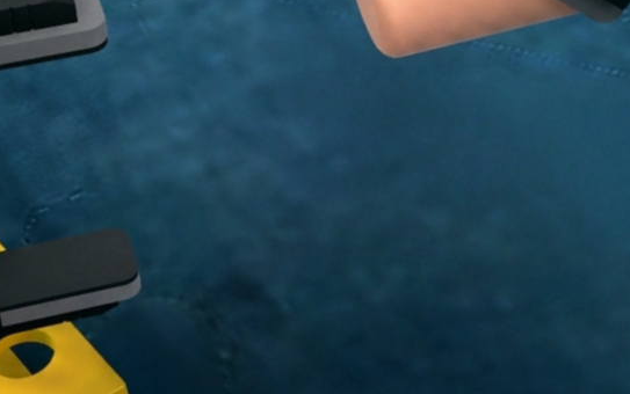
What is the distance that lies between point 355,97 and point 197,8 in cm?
10.0

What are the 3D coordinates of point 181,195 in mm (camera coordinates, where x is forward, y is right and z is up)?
(781, -56, 1)

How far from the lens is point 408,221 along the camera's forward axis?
2.489 feet

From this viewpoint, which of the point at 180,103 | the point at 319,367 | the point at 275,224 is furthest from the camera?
the point at 180,103

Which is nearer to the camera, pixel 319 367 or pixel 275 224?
pixel 319 367

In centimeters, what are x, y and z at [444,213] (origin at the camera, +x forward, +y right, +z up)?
(76.0, 5.3, -0.7)

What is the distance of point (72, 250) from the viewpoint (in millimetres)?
497

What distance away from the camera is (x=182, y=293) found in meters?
0.740

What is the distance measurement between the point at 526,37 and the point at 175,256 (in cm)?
19.5

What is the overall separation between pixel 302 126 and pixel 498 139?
84 millimetres

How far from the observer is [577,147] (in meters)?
0.782

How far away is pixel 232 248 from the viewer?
75.6 centimetres

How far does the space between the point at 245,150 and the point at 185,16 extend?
0.321 ft

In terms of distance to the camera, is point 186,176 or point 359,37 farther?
point 359,37

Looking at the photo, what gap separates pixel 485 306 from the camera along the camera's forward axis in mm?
722

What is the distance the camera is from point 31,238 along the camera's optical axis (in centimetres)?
77.0

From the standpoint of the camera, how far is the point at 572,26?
838mm

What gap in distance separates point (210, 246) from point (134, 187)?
50 millimetres

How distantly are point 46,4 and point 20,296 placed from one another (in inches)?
3.44

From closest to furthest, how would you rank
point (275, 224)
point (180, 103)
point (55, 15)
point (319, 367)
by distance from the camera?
point (55, 15) < point (319, 367) < point (275, 224) < point (180, 103)

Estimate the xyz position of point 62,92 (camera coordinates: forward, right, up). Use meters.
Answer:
(0.835, -0.112, 0.047)

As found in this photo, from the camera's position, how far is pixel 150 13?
0.869m
